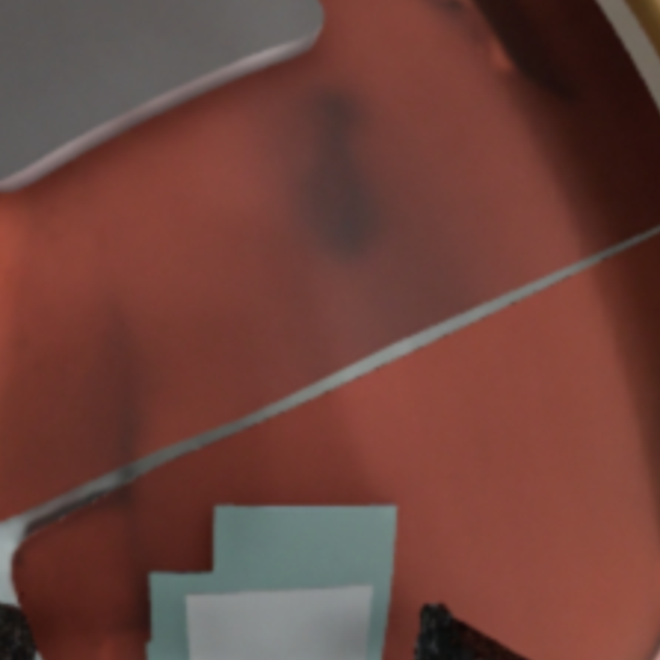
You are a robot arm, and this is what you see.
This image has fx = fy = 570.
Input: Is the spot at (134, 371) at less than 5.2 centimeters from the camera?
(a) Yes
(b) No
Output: b
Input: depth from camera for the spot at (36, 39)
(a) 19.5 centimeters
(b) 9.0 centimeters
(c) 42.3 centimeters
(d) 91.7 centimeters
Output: b
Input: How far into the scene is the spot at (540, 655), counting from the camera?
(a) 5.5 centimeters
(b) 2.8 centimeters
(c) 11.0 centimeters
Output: c
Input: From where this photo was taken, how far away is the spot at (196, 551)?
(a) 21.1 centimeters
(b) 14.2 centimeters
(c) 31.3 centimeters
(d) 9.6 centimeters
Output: d
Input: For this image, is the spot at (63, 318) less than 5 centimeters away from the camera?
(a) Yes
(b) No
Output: b
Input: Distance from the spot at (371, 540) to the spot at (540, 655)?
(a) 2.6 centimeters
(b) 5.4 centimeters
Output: b
